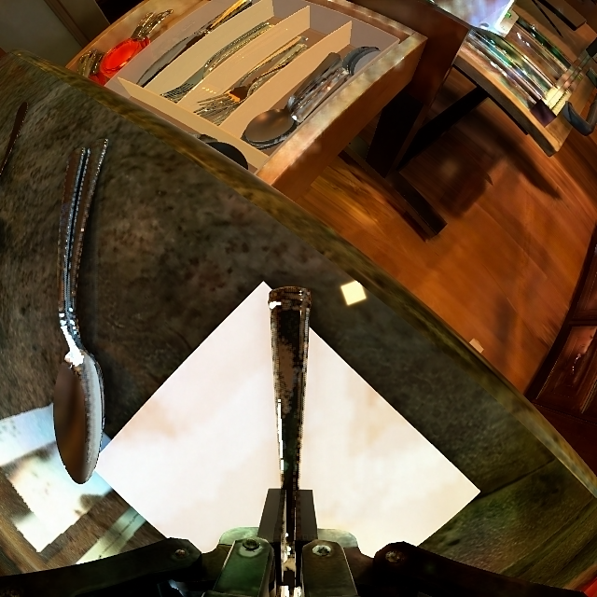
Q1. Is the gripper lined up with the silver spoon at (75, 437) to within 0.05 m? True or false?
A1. False.

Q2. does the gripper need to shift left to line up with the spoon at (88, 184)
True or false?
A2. True.

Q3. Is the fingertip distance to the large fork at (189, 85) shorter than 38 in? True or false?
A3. True.

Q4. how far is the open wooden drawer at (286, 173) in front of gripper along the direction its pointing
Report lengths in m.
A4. Approx. 0.115 m.

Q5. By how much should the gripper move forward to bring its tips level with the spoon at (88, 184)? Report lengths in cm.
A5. Approx. 1.6 cm.

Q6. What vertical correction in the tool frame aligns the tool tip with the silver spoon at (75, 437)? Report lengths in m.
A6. Up: 0.014 m.

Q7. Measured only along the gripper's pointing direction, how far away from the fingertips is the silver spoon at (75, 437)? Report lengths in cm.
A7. Approx. 1.0 cm.

